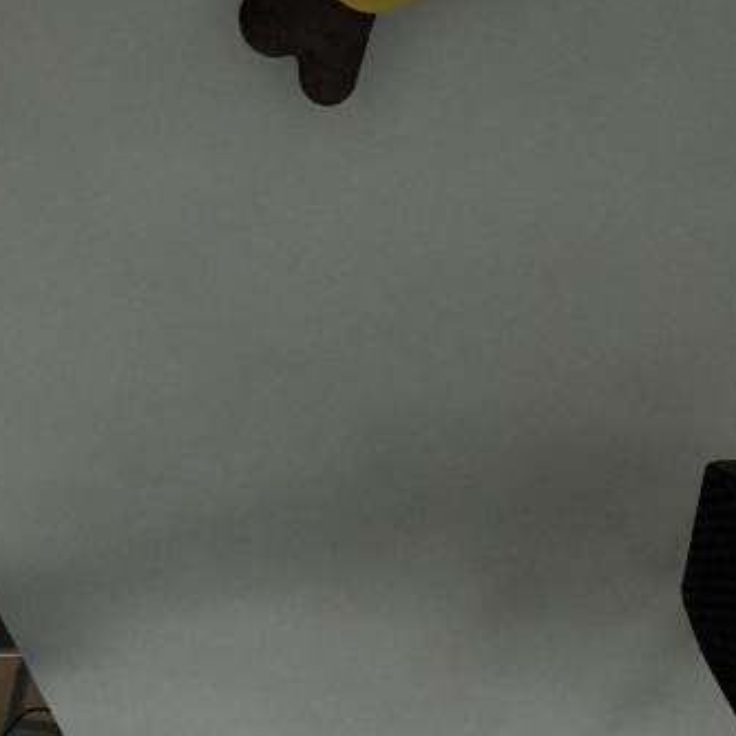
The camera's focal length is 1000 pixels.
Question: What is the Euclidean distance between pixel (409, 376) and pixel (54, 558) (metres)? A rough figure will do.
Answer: My estimate is 0.19 metres.

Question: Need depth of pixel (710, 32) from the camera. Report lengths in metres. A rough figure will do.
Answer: Roughly 0.20 metres from the viewpoint.

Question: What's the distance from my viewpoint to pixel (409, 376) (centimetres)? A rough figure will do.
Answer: Depth: 29 centimetres.

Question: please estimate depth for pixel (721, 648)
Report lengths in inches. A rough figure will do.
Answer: The camera is 5 inches from pixel (721, 648).

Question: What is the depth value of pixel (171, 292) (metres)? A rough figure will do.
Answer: Somewhere near 0.26 metres.

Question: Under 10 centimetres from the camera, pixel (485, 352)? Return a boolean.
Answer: false

